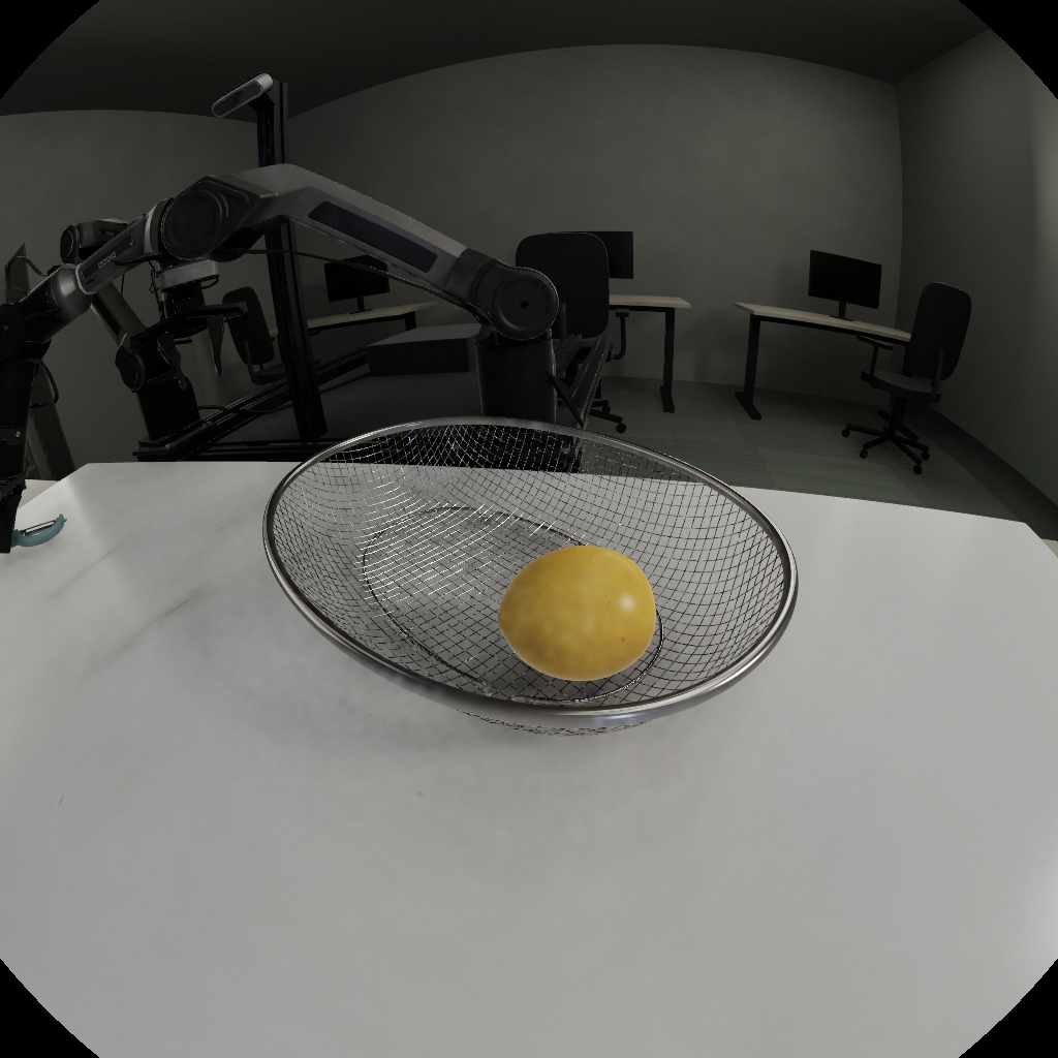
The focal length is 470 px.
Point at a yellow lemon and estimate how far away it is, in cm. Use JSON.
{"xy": [603, 619], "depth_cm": 16.9}
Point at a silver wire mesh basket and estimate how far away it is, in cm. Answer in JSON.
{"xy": [541, 716], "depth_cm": 12.1}
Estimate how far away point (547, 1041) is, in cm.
8.0
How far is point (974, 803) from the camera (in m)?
0.12
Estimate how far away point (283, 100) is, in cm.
36.1
